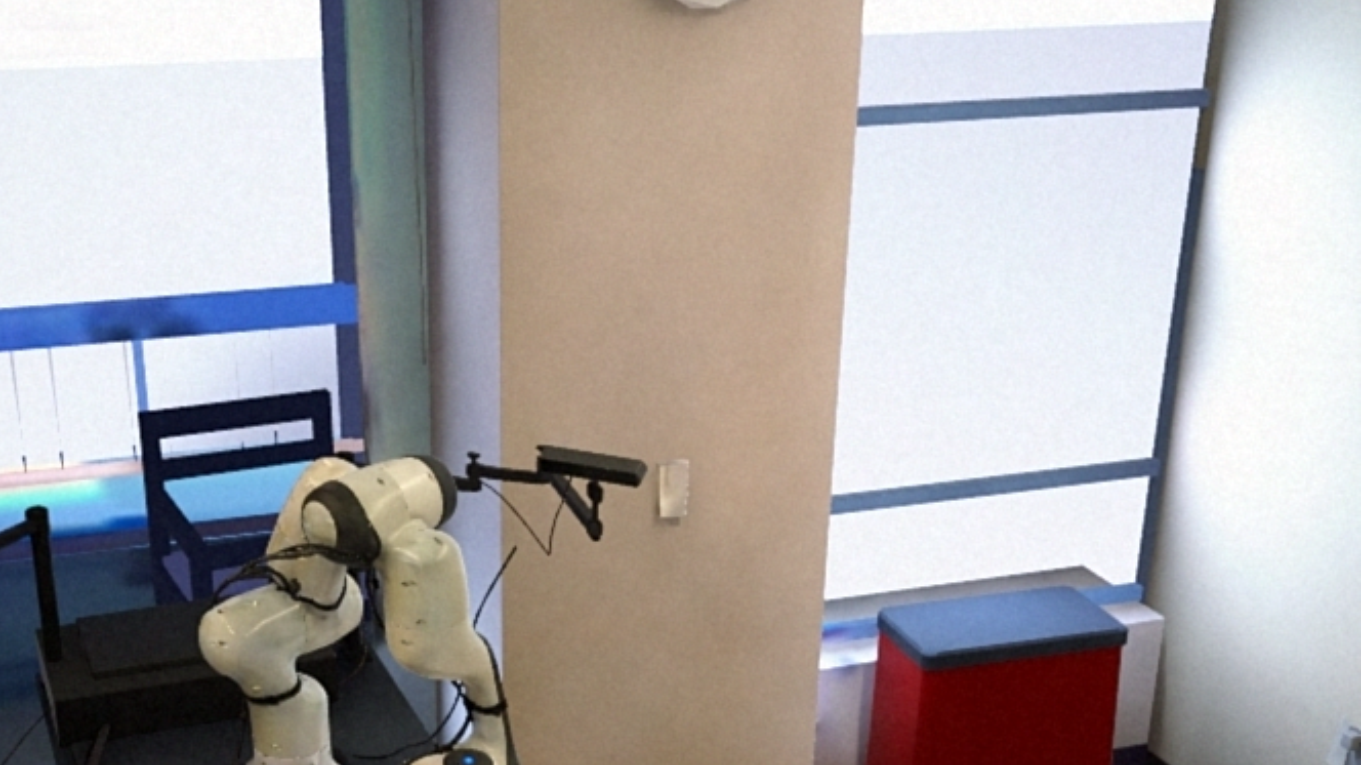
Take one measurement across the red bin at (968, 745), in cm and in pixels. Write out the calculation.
True size ≈ 56.4 cm
Edge pixels: (869, 732), (1112, 754)
Size in the image = √((1112 - 869)² + (754 - 732)²) = 244 px
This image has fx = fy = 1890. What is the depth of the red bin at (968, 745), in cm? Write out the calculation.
Distance = focal length · true size / size in the image = 1890 · 56.4 / 244 = 436.9 cm
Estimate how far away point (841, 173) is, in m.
3.575
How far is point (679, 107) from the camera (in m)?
3.423
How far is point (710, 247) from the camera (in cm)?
354.8
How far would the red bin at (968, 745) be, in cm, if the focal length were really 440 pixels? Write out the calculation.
Distance = focal length · true size / size in the image = 440 · 56.4 / 244 = 101.7 cm
